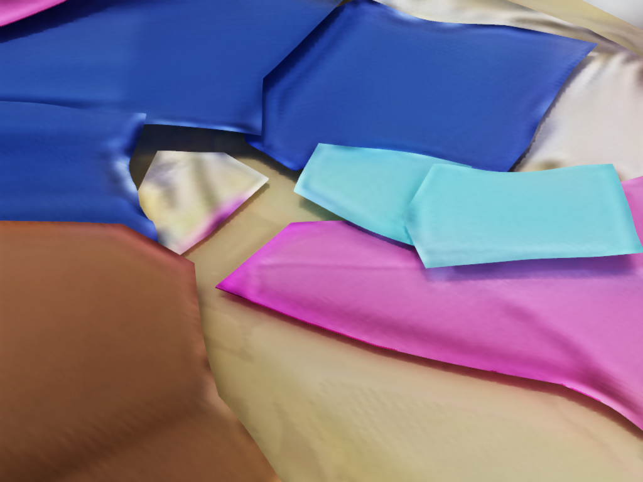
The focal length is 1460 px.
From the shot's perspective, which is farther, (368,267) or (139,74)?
(139,74)

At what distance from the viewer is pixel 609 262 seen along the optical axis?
0.33 metres

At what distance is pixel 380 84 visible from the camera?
38.7cm

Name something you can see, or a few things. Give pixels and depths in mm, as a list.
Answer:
- light turquoise scrap (578, 211): 324 mm

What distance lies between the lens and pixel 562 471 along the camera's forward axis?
27.4 centimetres

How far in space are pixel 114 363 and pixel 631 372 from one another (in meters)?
0.10

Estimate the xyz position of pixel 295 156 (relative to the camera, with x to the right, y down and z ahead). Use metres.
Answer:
(-0.006, -0.020, 0.350)

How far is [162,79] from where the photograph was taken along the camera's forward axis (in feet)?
1.18

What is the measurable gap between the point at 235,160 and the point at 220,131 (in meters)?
0.02

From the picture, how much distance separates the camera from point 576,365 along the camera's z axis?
0.960ft

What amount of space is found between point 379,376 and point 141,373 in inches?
1.93

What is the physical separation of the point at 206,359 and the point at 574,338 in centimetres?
7.7

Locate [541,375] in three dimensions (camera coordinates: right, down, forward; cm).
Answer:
(4.4, 2.7, 28.9)

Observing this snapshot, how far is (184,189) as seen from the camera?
340 mm

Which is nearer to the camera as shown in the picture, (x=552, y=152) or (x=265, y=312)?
(x=265, y=312)

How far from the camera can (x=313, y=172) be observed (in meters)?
0.34

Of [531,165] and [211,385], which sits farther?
[531,165]

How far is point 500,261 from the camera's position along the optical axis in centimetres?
30.8
